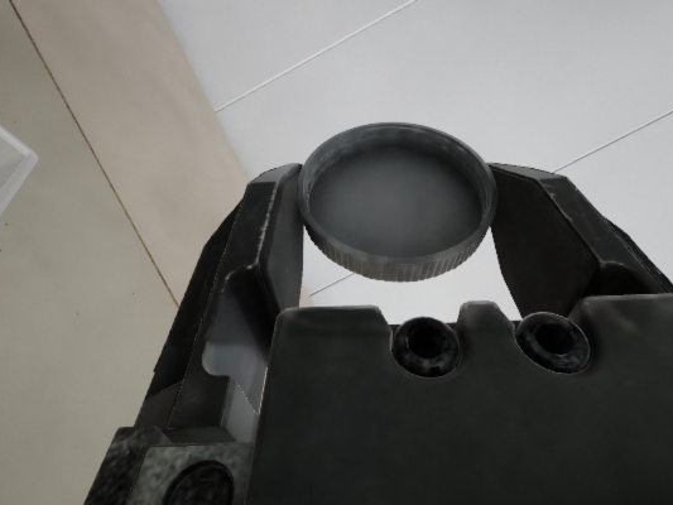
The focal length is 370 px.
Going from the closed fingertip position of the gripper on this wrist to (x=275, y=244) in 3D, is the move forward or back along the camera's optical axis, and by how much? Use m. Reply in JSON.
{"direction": "back", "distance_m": 0.037}

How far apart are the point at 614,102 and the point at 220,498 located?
85.6 cm

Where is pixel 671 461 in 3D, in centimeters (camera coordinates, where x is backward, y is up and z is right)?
(-2.2, -1.3, 2.1)

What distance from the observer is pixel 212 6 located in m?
0.710

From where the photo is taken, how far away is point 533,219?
0.073m

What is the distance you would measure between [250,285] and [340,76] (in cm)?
72.0

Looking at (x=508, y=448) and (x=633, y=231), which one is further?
(x=633, y=231)

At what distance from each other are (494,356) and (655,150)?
0.870m

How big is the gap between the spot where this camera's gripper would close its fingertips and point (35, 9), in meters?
0.424

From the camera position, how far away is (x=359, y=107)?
2.301ft

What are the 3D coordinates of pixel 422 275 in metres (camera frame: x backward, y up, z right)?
(-0.083, -0.005, 0.020)

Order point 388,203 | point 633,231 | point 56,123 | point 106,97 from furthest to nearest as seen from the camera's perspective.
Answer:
point 633,231 > point 106,97 > point 56,123 > point 388,203

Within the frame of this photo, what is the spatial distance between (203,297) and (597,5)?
34.32 inches

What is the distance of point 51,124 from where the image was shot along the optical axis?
29.9cm

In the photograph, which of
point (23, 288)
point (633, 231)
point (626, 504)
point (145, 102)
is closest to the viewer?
point (626, 504)

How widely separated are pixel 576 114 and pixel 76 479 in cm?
82.7

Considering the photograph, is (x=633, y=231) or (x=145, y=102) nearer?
(x=145, y=102)

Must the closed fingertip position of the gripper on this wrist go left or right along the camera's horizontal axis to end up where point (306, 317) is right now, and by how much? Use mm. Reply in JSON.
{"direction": "left", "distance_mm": 18}

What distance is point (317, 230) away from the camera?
0.276 ft

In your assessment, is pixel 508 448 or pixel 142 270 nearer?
pixel 508 448

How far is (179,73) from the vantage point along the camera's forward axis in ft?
2.063

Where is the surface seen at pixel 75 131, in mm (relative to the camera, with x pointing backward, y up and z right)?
(-321, 101, -219)

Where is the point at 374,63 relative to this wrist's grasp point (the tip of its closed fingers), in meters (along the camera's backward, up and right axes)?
(-0.582, 0.333, 0.057)

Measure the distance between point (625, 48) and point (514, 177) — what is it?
811 millimetres

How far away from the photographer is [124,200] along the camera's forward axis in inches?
13.30

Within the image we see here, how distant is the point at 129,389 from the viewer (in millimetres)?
252

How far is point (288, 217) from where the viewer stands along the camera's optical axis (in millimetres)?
81
